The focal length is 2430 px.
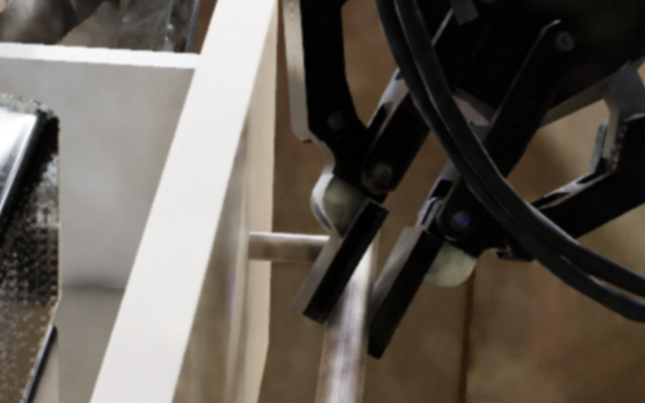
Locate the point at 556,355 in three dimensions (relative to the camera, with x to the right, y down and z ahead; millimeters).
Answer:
(133, 88, 1378)

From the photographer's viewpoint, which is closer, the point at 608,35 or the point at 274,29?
the point at 608,35

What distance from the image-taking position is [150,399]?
1.726 feet

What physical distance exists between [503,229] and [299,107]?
66 mm

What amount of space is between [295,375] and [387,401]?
0.055m

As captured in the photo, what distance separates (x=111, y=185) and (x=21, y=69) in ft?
0.153

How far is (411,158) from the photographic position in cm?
66.7

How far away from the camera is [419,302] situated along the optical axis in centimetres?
137.0

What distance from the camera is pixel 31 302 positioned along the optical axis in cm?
41.8

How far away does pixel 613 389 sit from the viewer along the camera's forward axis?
138.5cm

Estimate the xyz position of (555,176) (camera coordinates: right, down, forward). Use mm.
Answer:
(128, -14, 1332)

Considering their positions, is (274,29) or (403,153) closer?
(403,153)

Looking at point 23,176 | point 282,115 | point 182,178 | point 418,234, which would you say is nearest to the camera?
point 23,176

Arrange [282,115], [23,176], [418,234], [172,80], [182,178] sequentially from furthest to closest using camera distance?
[282,115] → [172,80] → [418,234] → [182,178] → [23,176]

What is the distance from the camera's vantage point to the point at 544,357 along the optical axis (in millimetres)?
1379

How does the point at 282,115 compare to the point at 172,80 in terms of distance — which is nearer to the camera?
the point at 172,80

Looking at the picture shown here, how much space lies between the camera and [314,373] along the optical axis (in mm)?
1394

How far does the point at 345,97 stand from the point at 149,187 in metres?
0.119

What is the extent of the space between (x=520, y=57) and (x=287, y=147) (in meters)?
0.665

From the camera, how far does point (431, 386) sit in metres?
1.392

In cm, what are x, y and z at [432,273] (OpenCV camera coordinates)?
(3.1, 2.0, 67.4)

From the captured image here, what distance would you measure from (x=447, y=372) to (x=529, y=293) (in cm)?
6.9

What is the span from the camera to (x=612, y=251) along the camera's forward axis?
1.348 metres
